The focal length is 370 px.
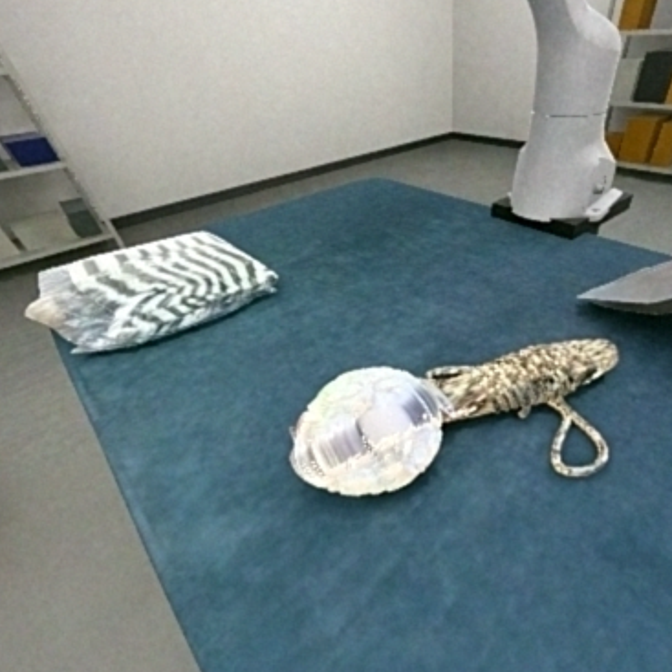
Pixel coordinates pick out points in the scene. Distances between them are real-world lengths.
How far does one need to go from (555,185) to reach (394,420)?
21.52 inches

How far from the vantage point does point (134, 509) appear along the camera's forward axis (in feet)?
1.018

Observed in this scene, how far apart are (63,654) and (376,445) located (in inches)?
46.10

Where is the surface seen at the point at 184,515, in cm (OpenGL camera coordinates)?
(-10.6, -14.1, -29.4)

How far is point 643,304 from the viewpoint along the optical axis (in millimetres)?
305

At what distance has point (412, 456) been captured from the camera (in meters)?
0.222

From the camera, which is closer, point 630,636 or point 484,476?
point 630,636

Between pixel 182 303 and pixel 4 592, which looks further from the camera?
pixel 4 592

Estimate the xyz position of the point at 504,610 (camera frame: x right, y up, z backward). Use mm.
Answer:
(100, -166, -177)

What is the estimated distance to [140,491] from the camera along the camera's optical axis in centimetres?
32.3

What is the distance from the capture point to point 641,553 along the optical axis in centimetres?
17.6

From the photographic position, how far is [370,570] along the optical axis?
22.0 centimetres

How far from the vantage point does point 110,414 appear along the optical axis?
1.353ft

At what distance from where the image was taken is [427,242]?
628 millimetres

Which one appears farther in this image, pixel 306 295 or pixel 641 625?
pixel 306 295

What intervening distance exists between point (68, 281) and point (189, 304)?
0.262 meters

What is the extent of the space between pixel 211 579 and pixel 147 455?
5.64 inches
